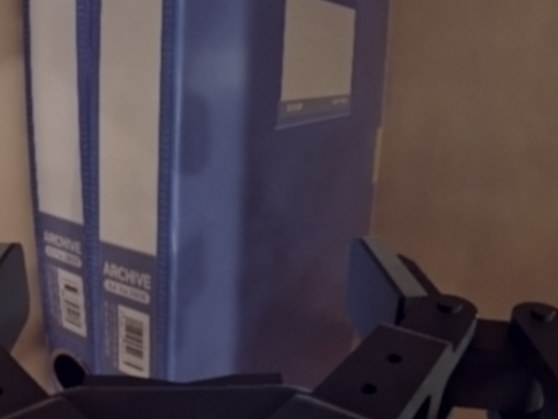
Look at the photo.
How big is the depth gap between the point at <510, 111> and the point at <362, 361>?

About 35.4 cm further away.

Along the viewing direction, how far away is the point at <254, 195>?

Looks like 22.9 cm.

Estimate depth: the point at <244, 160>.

It's roughly 21.6 cm from the lens.

